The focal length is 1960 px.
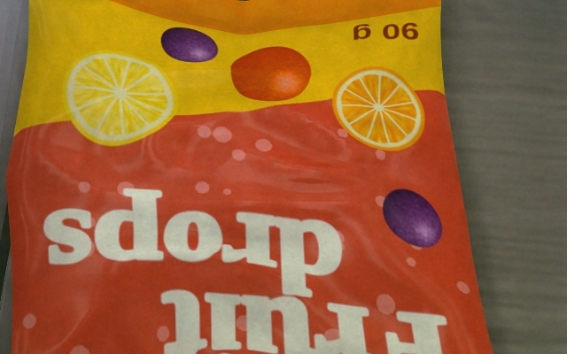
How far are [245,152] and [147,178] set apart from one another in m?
0.027

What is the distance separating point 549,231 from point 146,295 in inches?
4.65

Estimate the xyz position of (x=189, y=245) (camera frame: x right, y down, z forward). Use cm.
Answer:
(-2.4, 1.7, 49.4)

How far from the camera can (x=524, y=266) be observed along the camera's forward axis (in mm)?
532

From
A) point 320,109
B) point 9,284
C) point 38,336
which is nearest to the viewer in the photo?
point 38,336

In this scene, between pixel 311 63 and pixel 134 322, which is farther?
pixel 311 63

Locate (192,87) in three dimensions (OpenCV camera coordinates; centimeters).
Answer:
(-2.4, -2.4, 52.2)

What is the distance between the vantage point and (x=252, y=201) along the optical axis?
1.647 ft

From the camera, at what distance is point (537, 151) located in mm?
549

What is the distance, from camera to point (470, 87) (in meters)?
0.559

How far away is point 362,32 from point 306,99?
0.033m

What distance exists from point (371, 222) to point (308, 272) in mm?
22

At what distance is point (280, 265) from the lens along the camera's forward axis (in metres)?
0.499

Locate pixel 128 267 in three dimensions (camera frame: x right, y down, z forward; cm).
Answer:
(-3.9, 2.3, 48.9)

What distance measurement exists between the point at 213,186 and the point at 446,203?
0.064m

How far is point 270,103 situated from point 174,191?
0.037m

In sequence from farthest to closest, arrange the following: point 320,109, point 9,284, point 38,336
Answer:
point 9,284
point 320,109
point 38,336

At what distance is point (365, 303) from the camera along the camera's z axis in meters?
0.499

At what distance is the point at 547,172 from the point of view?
0.546 meters

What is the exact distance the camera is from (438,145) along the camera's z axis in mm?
527

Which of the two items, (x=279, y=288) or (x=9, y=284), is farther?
(x=9, y=284)

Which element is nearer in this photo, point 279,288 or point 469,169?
point 279,288

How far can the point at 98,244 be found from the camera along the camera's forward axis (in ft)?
1.610
